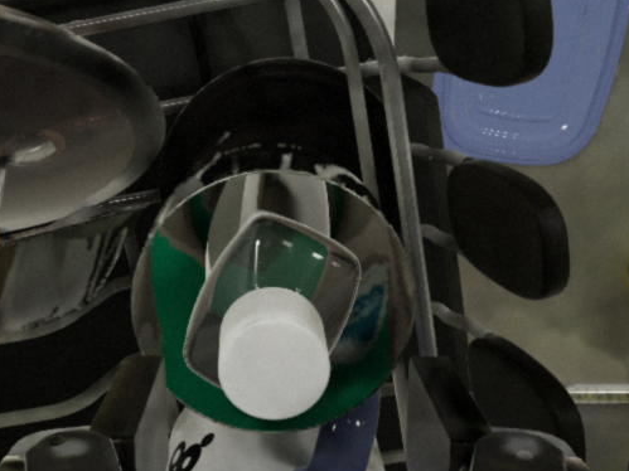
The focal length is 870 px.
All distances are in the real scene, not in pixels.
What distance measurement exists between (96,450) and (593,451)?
0.55 m

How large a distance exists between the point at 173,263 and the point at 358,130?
6.9 centimetres

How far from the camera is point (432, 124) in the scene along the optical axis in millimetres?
354

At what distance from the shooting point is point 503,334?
655 mm

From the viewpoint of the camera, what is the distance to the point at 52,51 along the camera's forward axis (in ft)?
0.65

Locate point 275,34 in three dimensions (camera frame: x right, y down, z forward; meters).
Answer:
(-0.016, -0.078, 0.339)

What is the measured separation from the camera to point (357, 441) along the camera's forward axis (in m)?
0.24

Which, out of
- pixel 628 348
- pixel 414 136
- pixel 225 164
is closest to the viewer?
pixel 225 164

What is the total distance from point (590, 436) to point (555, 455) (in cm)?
54.0

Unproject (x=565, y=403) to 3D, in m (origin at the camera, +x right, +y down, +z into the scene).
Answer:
(0.070, 0.047, 0.248)

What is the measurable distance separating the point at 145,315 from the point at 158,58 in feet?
0.49

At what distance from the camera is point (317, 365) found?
17.7cm

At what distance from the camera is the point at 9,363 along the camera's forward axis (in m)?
0.38

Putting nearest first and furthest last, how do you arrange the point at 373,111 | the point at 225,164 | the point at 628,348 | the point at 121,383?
the point at 121,383 → the point at 225,164 → the point at 373,111 → the point at 628,348

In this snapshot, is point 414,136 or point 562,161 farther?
point 562,161

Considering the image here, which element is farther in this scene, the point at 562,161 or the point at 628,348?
the point at 628,348

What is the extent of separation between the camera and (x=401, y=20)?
576mm

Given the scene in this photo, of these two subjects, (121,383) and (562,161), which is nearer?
(121,383)

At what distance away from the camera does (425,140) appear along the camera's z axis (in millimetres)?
356

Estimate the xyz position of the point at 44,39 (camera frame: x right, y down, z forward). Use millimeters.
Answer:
(-62, -45, 195)

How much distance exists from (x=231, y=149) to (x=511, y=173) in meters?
0.08

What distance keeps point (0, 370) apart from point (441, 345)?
0.20 metres

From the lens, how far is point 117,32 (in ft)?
1.10
